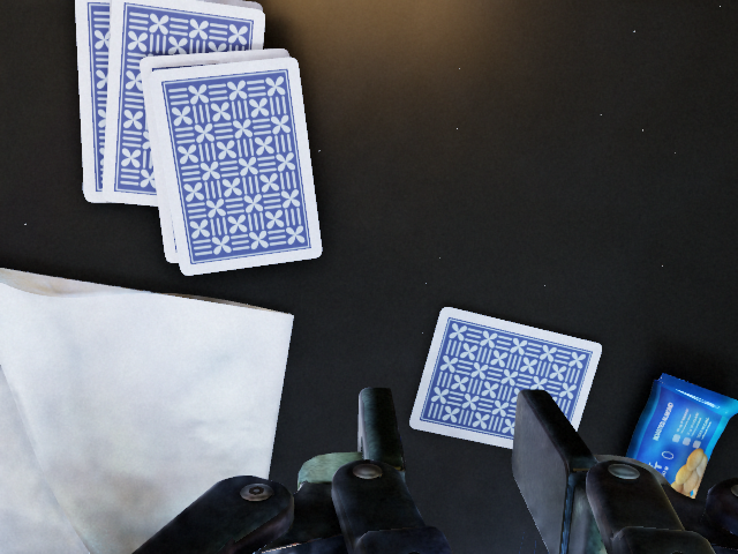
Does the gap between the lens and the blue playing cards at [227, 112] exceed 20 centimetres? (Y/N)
Y.
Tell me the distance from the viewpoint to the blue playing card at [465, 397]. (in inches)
~14.2 inches.
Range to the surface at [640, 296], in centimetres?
~37.0 centimetres.
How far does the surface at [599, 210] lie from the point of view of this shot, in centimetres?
~35.9 centimetres.
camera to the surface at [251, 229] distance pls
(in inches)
~12.6 inches.
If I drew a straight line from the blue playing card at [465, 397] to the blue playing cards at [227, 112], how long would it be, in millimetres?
~177 millimetres.
